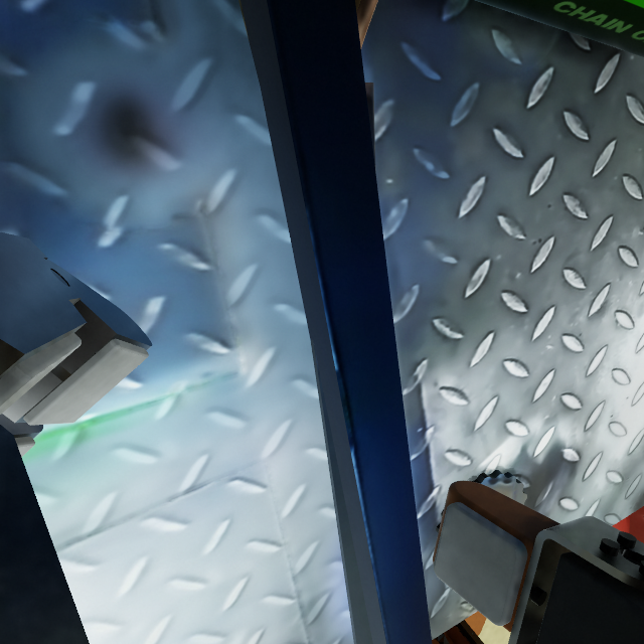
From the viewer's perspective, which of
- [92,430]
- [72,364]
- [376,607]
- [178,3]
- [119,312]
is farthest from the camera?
[376,607]

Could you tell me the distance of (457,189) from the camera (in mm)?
272

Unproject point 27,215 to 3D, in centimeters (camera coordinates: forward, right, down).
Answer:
(19.5, -11.1, -4.0)

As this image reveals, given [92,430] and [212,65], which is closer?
[212,65]

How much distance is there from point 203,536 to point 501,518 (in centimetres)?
18.3

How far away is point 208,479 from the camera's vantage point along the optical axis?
0.856ft

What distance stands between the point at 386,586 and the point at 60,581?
0.303 meters

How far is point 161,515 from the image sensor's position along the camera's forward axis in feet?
0.839

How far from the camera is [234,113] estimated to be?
0.704ft

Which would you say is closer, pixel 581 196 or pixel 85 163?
pixel 85 163

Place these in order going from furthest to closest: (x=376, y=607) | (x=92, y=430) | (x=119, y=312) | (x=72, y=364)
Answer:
(x=376, y=607) → (x=92, y=430) → (x=119, y=312) → (x=72, y=364)

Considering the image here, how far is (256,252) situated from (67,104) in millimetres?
92

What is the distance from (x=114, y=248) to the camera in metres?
0.211

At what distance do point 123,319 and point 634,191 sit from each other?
327 millimetres

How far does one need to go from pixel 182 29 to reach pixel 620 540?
0.218 metres

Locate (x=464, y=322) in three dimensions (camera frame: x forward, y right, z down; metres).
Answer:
(0.301, 0.083, 0.000)

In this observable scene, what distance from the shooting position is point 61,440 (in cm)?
22.4

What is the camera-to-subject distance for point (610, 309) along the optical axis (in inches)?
13.90

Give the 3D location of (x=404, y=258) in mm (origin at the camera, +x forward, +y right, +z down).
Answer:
(271, 43, -33)

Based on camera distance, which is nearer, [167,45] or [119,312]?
[119,312]

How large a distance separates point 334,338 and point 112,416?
0.105m

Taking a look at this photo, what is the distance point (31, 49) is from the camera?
0.180 metres

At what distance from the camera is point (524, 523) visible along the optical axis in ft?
0.441
